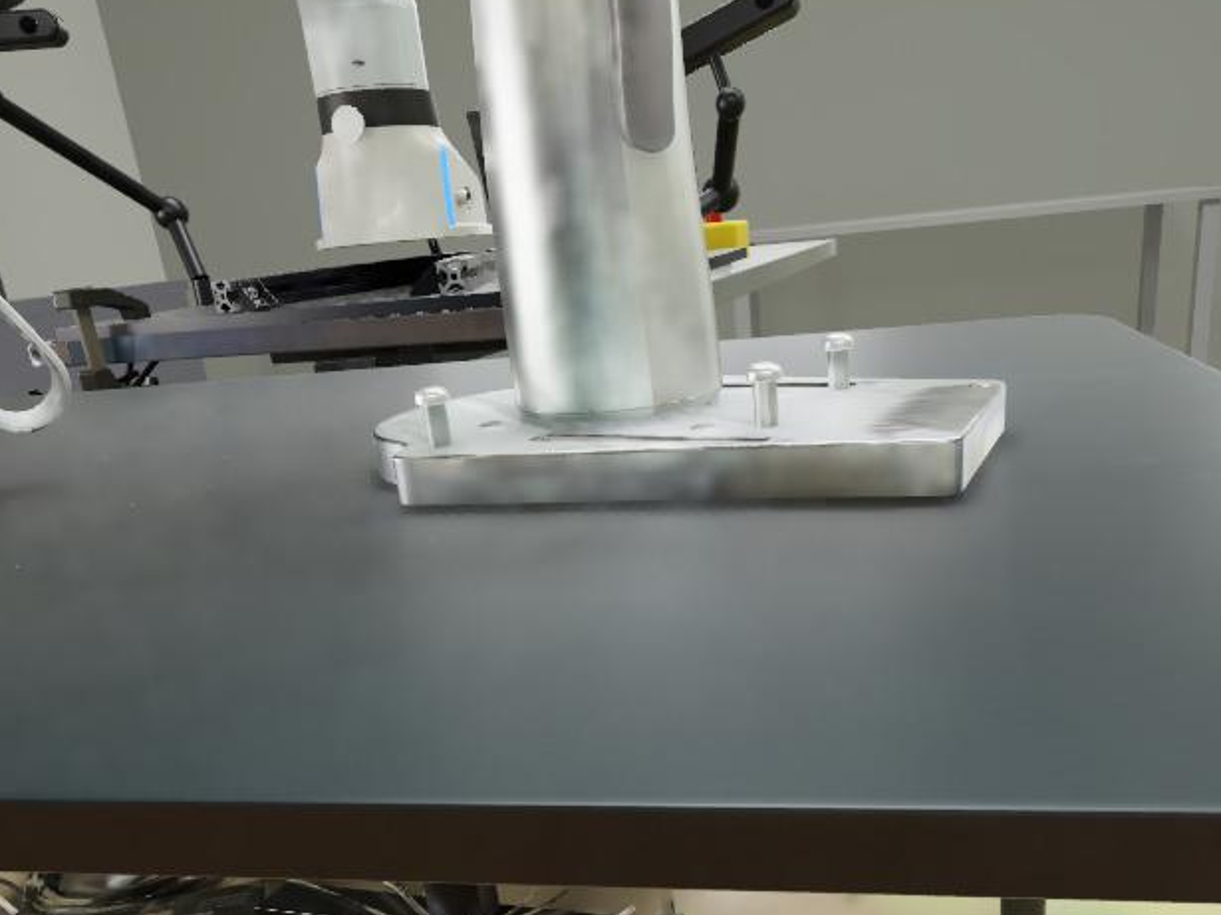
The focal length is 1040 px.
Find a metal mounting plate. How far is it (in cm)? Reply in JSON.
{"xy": [832, 439], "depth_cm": 36.3}
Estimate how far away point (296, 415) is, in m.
0.68
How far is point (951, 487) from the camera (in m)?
0.35
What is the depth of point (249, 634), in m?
0.30
